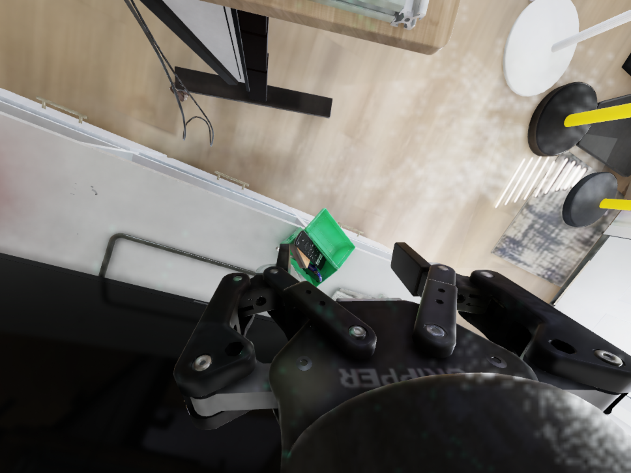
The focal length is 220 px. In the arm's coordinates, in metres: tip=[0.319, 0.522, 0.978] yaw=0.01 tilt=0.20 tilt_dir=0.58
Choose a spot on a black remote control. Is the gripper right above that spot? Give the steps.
Black remote control: pixel (301, 242)
Spot straight below the gripper: (271, 186)
Error right in the image ≈ 0.025 m
Error up in the image ≈ -0.087 m
Image right, in the arm's axes = (cos(yaw), sin(yaw)) = (cos(0.01), sin(0.01)) = (1.000, 0.010)
Image up, in the arm's axes = (-sin(yaw), cos(yaw)) = (-0.010, 1.000)
Move = error right * image right + error up * image up = 0.025 * (1.000, 0.010) + (-0.087) * (-0.010, 1.000) = (0.026, -0.087) m
Target = tip + move = (0.319, 0.522) + (0.026, -0.087) = (0.345, 0.435) m
Length of the move = sqrt(0.026^2 + (-0.087)^2) = 0.091 m
Lined up (within 0.02 m)? 0.091 >= 0.02, so no
